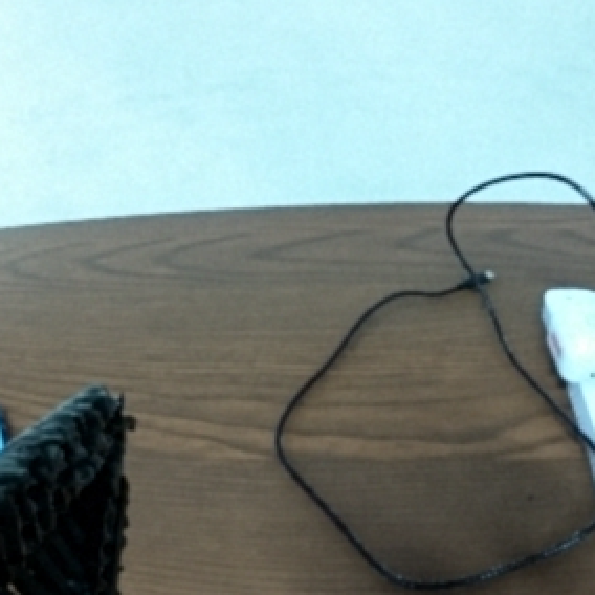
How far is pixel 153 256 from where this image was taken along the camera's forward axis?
1.869 feet

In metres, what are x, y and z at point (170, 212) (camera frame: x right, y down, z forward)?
(-0.149, -0.100, 0.651)

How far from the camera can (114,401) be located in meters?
0.095

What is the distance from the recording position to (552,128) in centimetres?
52.8

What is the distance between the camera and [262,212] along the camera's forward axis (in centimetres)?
62.0

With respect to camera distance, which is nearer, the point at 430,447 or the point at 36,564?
the point at 36,564

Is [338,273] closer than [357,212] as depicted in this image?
Yes

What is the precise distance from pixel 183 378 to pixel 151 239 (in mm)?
235

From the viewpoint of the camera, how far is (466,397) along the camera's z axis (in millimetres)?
364

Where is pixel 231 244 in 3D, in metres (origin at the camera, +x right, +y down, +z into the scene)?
(-0.067, -0.054, 0.570)

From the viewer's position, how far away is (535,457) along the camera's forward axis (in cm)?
31.4

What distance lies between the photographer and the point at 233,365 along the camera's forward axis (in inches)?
16.49

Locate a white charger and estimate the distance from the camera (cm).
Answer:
[585,327], 31.8 cm

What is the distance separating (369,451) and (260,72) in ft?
1.281

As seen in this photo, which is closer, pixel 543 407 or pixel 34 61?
pixel 543 407

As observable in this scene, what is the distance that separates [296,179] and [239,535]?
0.406m

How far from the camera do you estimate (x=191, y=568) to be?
284mm

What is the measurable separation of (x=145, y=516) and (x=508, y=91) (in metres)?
0.494
